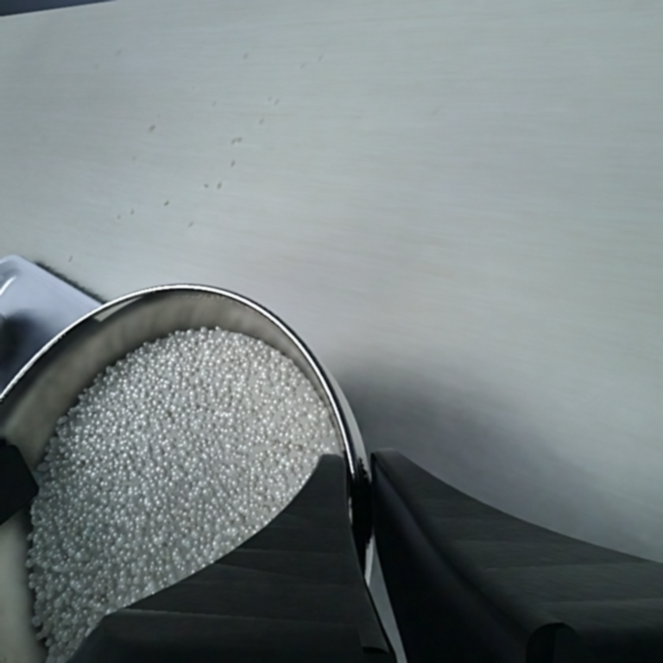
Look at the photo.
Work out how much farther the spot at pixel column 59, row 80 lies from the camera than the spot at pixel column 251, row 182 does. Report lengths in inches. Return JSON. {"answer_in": 5.3}
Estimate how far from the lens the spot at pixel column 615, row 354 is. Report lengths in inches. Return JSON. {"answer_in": 5.8}
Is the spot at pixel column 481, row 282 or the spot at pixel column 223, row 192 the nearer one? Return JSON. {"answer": "spot at pixel column 481, row 282"}
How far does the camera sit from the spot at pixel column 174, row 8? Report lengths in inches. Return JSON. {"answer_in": 14.2}
